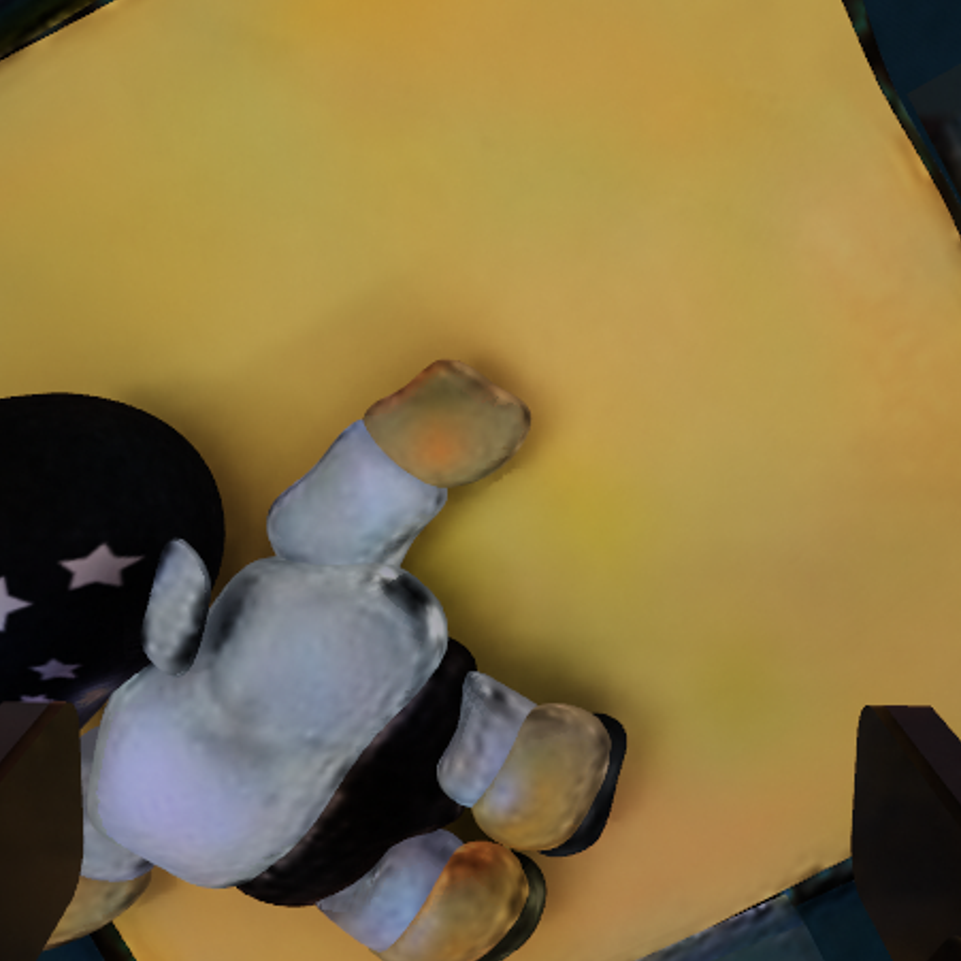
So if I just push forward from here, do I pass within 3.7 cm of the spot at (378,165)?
No.
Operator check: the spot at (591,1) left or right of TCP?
Right.
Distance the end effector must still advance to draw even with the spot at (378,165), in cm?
Looks like 19.1 cm.
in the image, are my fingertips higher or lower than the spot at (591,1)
The fingertips are lower in the image.
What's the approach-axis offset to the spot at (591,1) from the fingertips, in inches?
Still 7.5 in.
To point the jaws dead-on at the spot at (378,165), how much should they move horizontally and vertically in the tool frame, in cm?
Move 2.5 cm to the left and 7.1 cm up.
